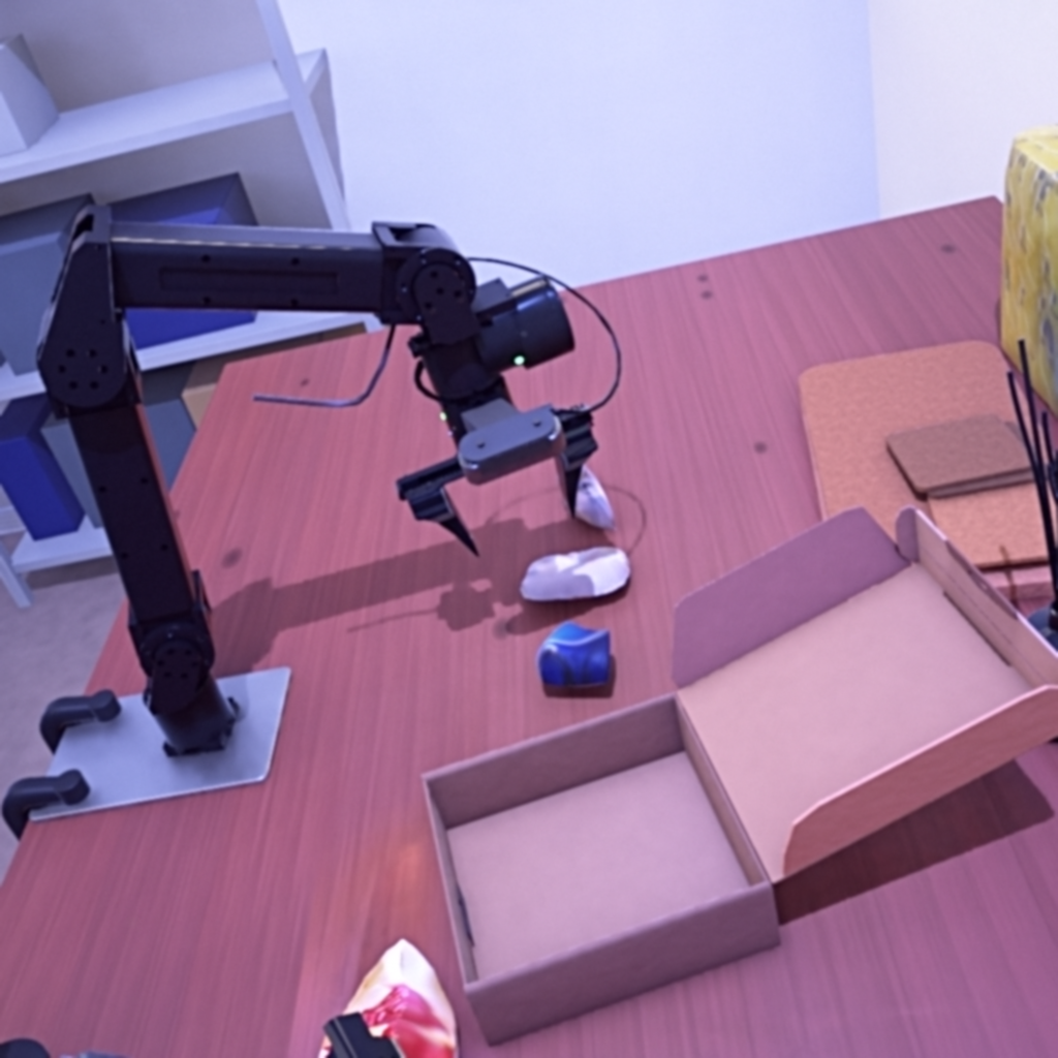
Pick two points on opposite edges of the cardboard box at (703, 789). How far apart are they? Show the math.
True size: about 43.2 cm
Edge pixels: (457, 956), (999, 591)
Apparent size = sqrt((999 - 457)^2 + (956 - 591)^2) = 653 px
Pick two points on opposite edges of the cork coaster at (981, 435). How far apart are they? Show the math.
True size: about 10.7 cm
Edge pixels: (900, 465), (1018, 440)
Apparent size = sqrt((1018 - 900)^2 + (465 - 440)^2) = 121 px
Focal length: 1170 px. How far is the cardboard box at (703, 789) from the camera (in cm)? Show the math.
Depth = focal length * true size / apparent size = 1170 * 43.2 / 653 = 77.4 cm
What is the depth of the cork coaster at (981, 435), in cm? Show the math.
Depth = focal length * true size / apparent size = 1170 * 10.7 / 121 = 103.5 cm
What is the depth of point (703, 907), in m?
0.709
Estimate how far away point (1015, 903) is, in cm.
73.2
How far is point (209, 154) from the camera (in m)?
2.493
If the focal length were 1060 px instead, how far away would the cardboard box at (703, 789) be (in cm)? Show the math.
Depth = focal length * true size / apparent size = 1060 * 43.2 / 653 = 70.1 cm
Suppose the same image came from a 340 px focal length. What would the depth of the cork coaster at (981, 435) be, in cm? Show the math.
Depth = focal length * true size / apparent size = 340 * 10.7 / 121 = 30.1 cm
